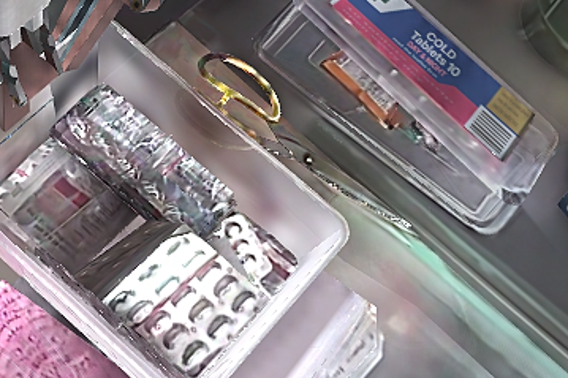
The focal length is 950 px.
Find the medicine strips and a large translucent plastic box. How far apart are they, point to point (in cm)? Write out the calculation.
Medicine strips: at (92, 211), depth ~ 66.1 cm
Large translucent plastic box: at (315, 233), depth ~ 63.9 cm
Difference in the image plane ~ 15.4 cm
Depth difference = 66.1 - 63.9 = 2.2 cm
Distance = sqrt(difference in the image plane**2 + depth difference**2) = sqrt(15.4**2 + 2.2**2) = 15.6 cm
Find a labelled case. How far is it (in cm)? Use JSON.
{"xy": [423, 56], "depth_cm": 75.5}
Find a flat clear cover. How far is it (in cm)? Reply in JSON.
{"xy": [329, 309], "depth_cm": 67.4}
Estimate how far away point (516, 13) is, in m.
0.826
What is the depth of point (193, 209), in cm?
66.2
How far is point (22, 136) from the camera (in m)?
0.643
